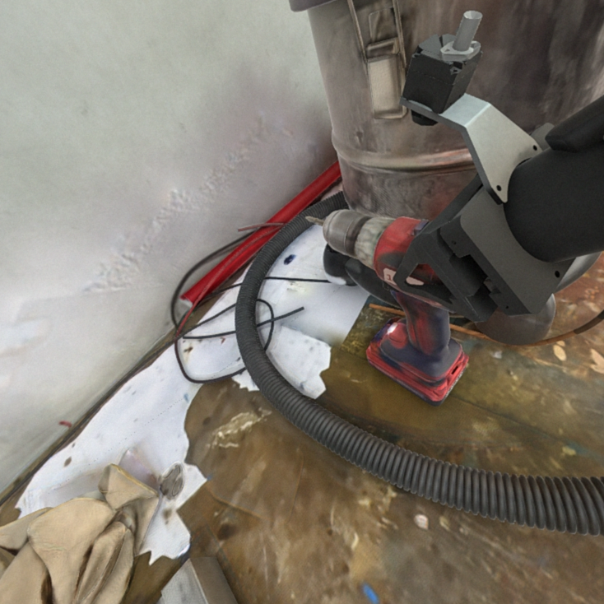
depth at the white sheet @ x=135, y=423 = 0.48 m
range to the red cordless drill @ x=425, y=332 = 0.29 m
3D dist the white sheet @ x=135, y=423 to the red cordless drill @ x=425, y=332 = 0.50 m
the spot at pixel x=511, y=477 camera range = 0.25 m
